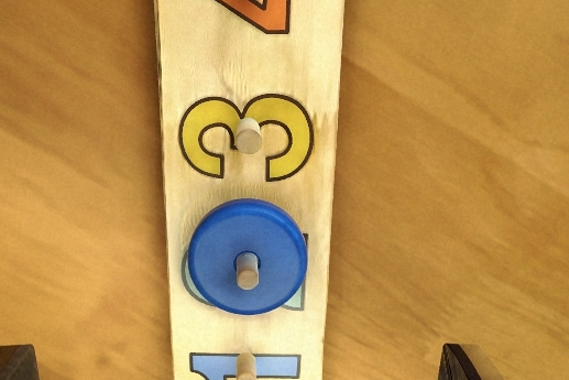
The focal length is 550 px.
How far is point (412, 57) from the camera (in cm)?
17.4
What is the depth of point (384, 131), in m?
0.182
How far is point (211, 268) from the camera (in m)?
0.174
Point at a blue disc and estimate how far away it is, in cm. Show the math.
Pixel: (288, 264)
Opposite edges: (187, 256), (308, 256)
Span in pixels = 308 - 187 = 121 px
True span: about 3.8 cm
Depth = focal length * true span / span in pixels = 550 * 3.8 / 121 = 17.3 cm
